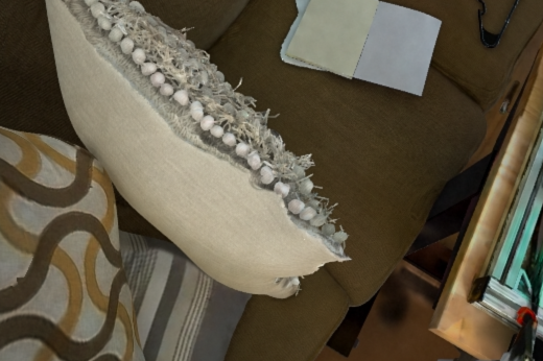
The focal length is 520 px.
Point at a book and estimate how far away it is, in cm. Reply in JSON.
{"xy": [356, 48], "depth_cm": 114.0}
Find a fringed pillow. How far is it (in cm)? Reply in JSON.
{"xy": [221, 211], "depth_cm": 57.5}
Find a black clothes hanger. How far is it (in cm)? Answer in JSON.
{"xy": [492, 41], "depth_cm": 125.2}
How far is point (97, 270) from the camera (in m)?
0.591
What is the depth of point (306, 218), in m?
0.558
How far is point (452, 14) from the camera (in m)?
1.262
